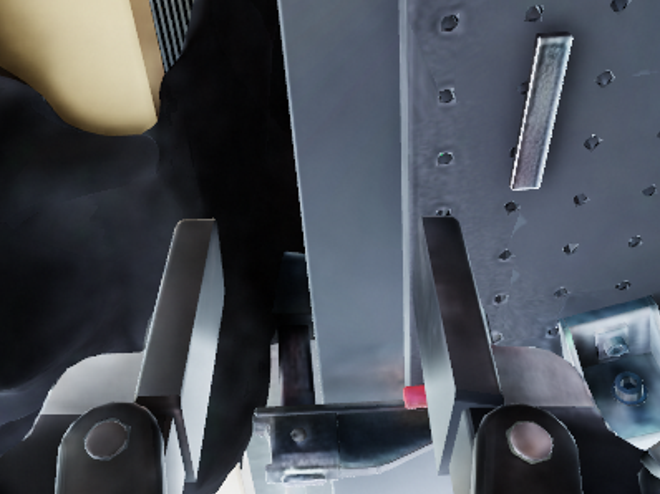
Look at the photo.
**Question:** Where's the flat bar at (541, 121) relative to the claw, left or right?
**Answer:** right

**Question:** Along the gripper's axis, how far is the flat bar at (541, 121) ahead of the jaws?
**Answer:** approx. 3.7 in

